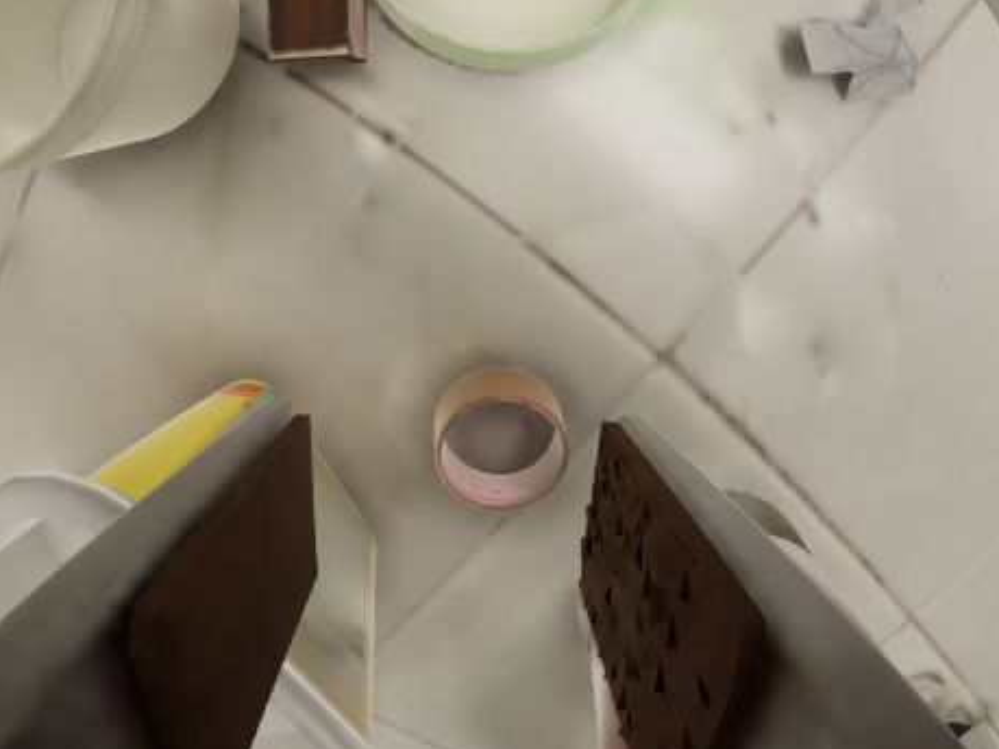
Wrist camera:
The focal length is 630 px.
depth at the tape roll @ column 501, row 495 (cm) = 15
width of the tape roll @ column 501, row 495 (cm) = 3
